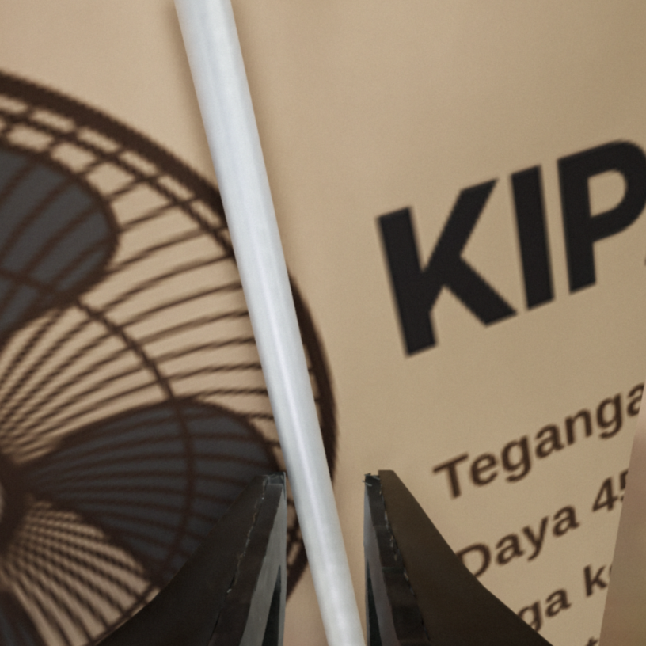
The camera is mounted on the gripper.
What's the range from the camera to the surface at (137, 233)? Report lengths in meters. Number only.
0.09
What's the range from the camera to the light grey rod at (219, 82)? Report lengths in meters. Number only.
0.08
What's the range from the camera to the surface at (128, 257)? Report lengths in meters. Number only.
0.09
What's the range from the camera to the surface at (57, 203)? Report lengths in meters. Number only.
0.08
What's the range from the camera to the surface at (315, 571)? Report lengths in meters. Number only.
0.11
What's the range from the camera to the surface at (586, 486)? Report lengths in meters. Number only.
0.13
